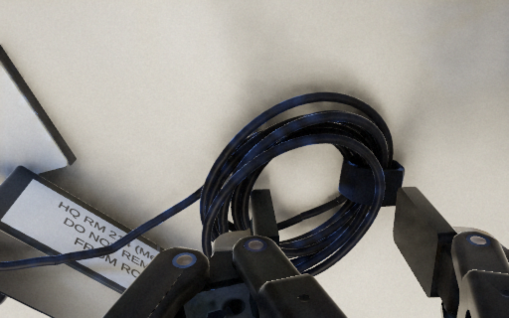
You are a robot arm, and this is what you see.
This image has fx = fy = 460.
what in-plane offset gets the end effector aligned with the dark cable located at column 147, row 225 in the wrist cam view
Measure in mm.
left: 71 mm, then down: 15 mm
sideways move needed to align with the spot at column 472, row 74? Measure in mm.
right: 51 mm
how far left or right do the fingers have to go to be in line with the spot at column 448, row 47
Measure in mm.
right: 41 mm
Estimate the left/right move needed to align the gripper with the spot at column 421, row 19. Measure in mm.
right: 30 mm
tcp to the dark cable located at column 147, row 225 along the approach axis, how far
Measure in mm.
17 mm
